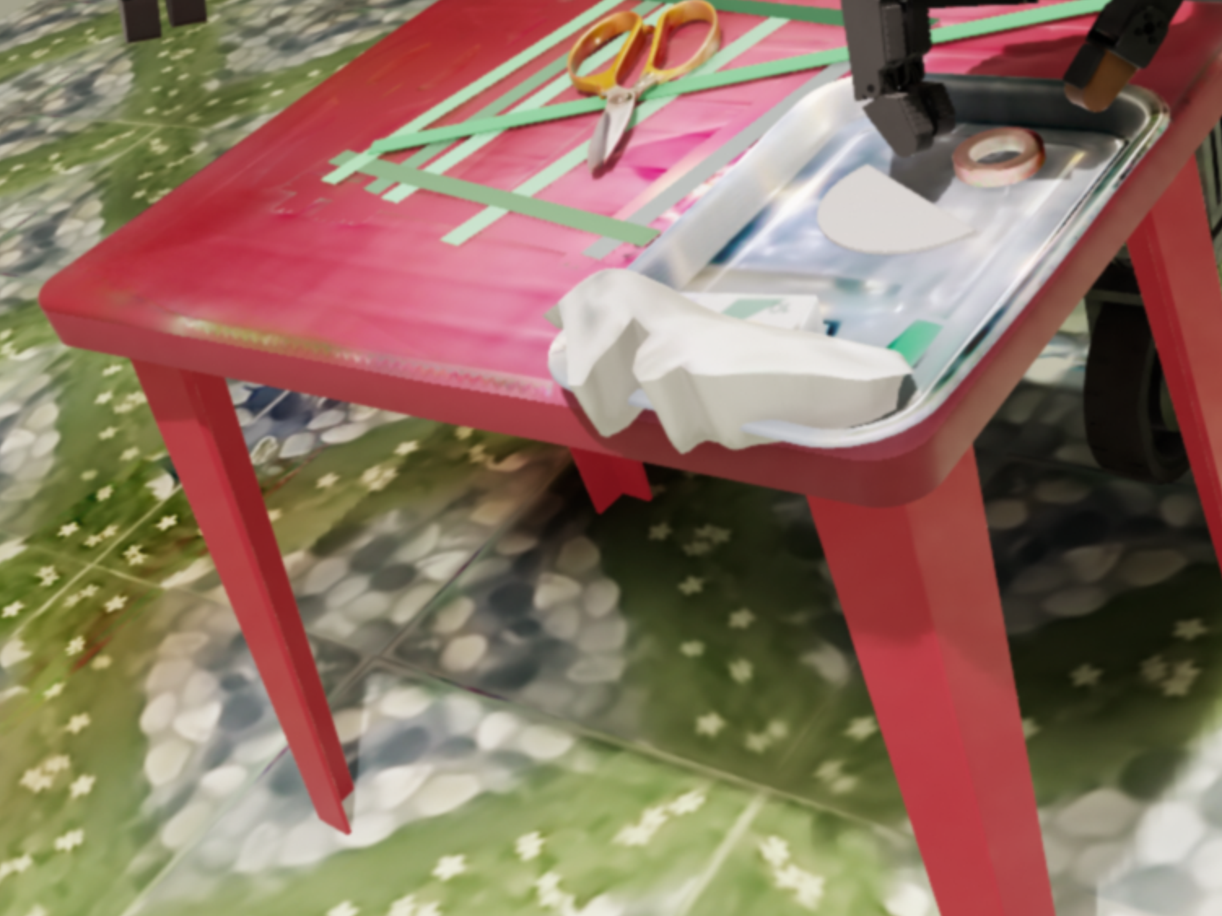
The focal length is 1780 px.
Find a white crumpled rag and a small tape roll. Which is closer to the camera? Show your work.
White crumpled rag: at (612, 353), depth ≈ 76.6 cm
Small tape roll: at (1029, 139), depth ≈ 89.3 cm
Depths: 76.6 < 89.3
Closer to the camera: white crumpled rag
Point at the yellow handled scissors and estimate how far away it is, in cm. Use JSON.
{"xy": [604, 134], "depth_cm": 103.7}
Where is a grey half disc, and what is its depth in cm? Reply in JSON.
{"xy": [858, 210], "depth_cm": 89.5}
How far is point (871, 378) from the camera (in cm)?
72.8
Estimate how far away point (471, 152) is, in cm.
109.1
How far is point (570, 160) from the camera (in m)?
1.04
